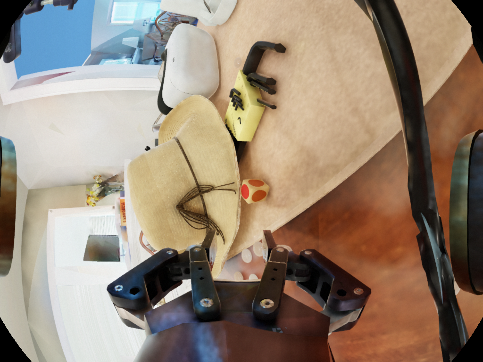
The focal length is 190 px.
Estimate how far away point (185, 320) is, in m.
0.063
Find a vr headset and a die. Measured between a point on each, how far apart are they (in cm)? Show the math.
Vr headset: pixel (185, 49), depth ≈ 24.6 cm
Die: pixel (259, 192), depth ≈ 19.8 cm
Offset in the image plane ≈ 24.7 cm
Depth offset = 24.6 - 19.8 = 4.8 cm
Straight-line distance = √(offset in the image plane² + depth offset²) = √(24.7² + 4.8²) = 25.2 cm
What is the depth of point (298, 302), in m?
0.077
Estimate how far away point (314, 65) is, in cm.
13.8
